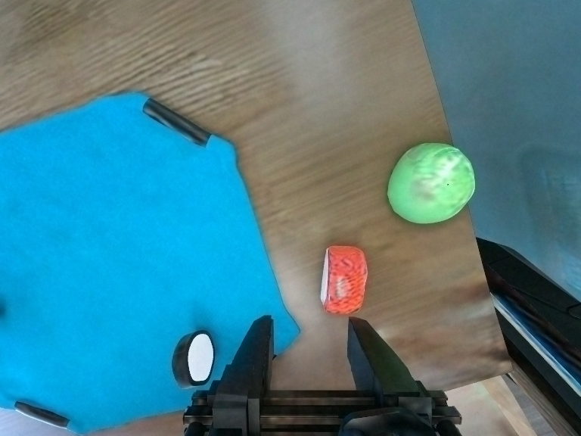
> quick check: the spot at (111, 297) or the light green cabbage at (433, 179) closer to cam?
The light green cabbage at (433, 179).
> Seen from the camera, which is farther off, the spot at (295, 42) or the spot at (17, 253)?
The spot at (17, 253).
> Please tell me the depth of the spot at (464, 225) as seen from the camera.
17.8 centimetres.
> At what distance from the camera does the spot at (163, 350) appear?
20.1 centimetres.
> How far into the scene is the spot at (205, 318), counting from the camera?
19.4 centimetres.
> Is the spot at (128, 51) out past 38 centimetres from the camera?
Nope.
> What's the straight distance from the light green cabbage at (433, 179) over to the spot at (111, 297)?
28.9 centimetres.
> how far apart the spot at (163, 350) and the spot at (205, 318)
5.6 centimetres.
